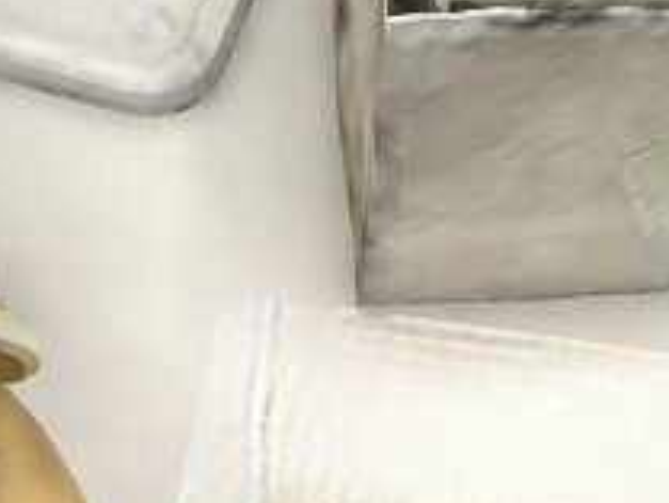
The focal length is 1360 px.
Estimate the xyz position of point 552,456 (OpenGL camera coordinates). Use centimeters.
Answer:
(6.2, -5.9, -38.5)

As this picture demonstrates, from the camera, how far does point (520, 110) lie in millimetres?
318

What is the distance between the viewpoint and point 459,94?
312 millimetres

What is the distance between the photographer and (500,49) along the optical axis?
0.299 metres

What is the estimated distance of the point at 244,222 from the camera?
1.384ft

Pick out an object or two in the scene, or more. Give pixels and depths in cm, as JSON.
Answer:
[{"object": "grey box", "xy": [488, 40], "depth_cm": 29.6}]

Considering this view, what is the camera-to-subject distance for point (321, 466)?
15.04 inches

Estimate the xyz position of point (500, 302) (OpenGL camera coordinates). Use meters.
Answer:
(0.050, -0.015, -0.408)

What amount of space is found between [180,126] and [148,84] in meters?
0.016

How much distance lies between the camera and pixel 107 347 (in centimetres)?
40.0

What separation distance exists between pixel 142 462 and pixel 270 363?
46 millimetres

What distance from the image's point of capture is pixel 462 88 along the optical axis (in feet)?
1.018

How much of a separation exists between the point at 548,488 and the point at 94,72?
0.188m

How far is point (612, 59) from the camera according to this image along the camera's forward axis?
0.999ft
